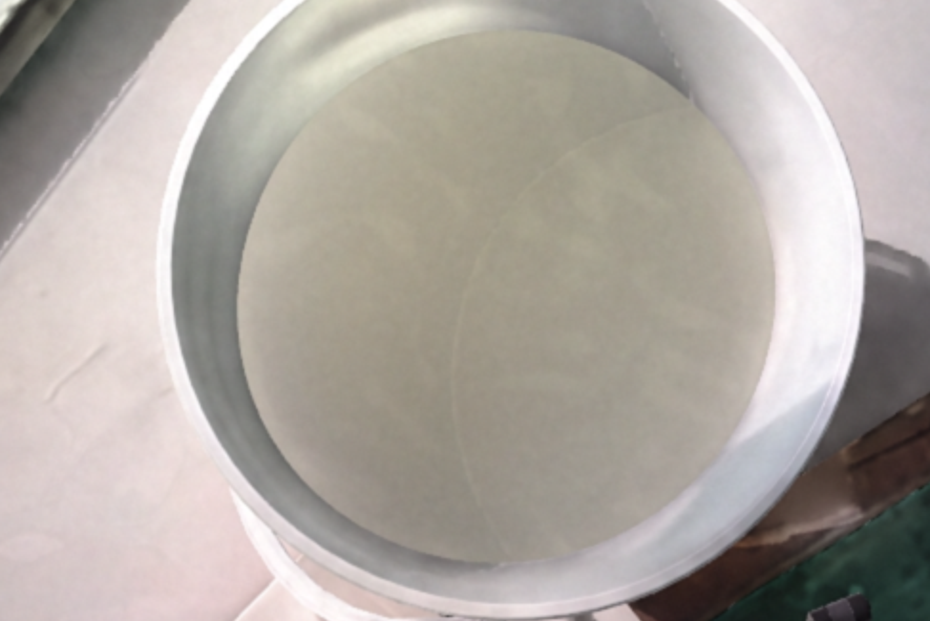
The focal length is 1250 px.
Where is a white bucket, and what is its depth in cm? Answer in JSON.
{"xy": [421, 352], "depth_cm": 52.1}
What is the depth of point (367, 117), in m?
0.539
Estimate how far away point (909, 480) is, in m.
0.699
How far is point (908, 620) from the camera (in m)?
0.681
